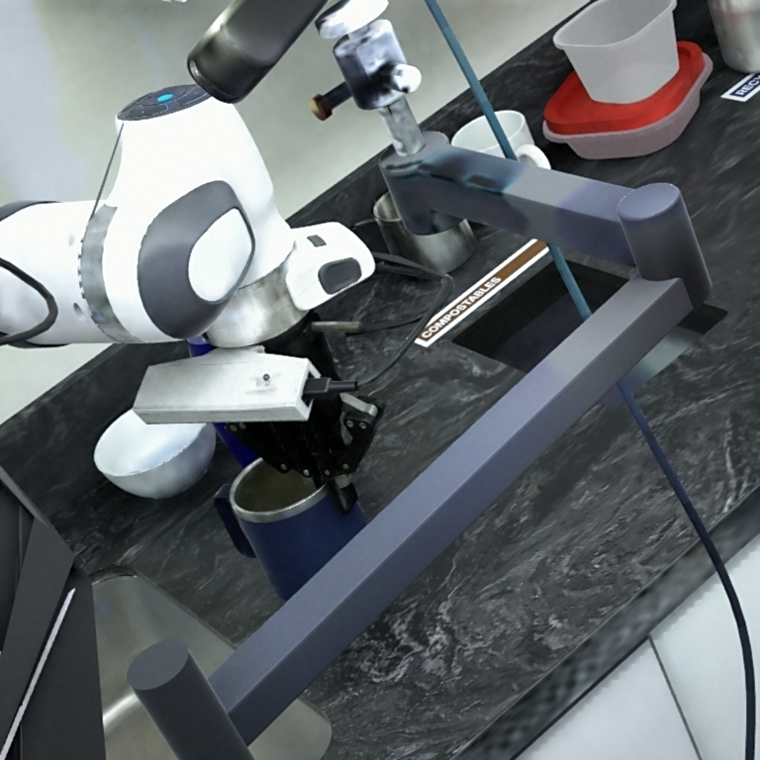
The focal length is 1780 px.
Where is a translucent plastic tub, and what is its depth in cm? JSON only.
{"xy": [594, 42], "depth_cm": 185.5}
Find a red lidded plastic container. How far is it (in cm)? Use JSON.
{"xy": [665, 121], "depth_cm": 176.9}
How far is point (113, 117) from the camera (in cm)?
164.2
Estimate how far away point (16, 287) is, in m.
1.156
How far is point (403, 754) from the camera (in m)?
1.257
